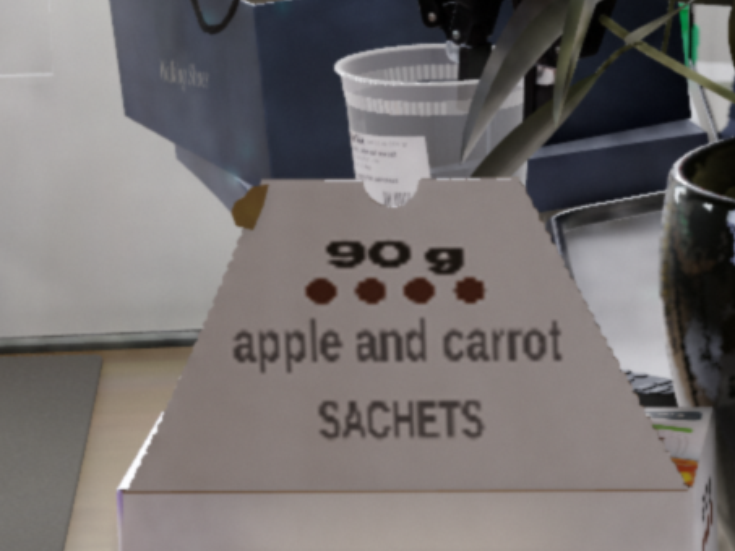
Tell me how far into the scene the spot at (643, 279) sits, measured from the camera. Report lengths in m. Return JSON. -> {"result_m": 3.85}
In terms of depth, which comes first from the camera: the spot at (164, 17) or the spot at (434, 318)? Return JSON. -> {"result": "spot at (434, 318)"}
Checking: how far is the spot at (434, 435) from my camera right now? Report lengths in m. Return JSON. -> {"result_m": 2.86}
From the camera, how far is the spot at (703, 214)? Report lengths in m. Return JSON. -> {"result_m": 2.97}
Depth estimate for the spot at (416, 15), please. Report lengths in m. Return JSON. -> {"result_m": 3.96}
Give me the range from the camera to the spot at (231, 12). Report lengths in m. Return JSON. -> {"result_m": 3.68}
Please give distance of the spot at (164, 17) from the spot at (703, 214). Report lengths in m. Return JSON. -> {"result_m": 1.16}
